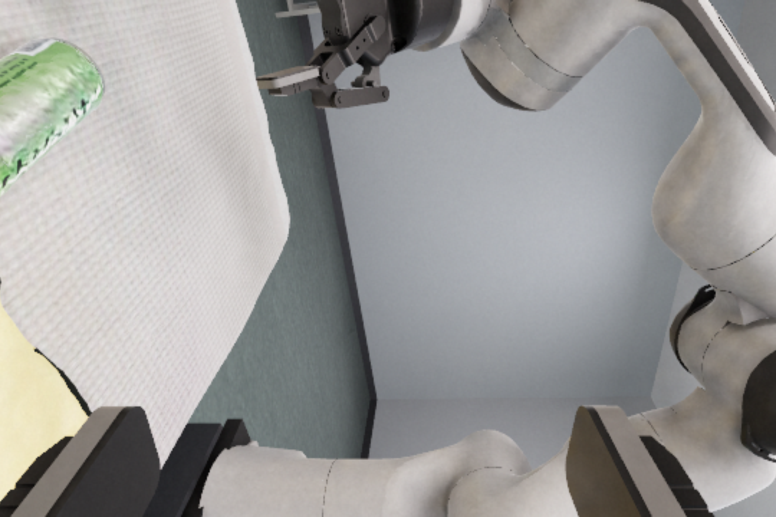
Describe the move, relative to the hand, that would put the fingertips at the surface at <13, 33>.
0.275 metres to the left; 0.071 metres up; 0.311 metres forward
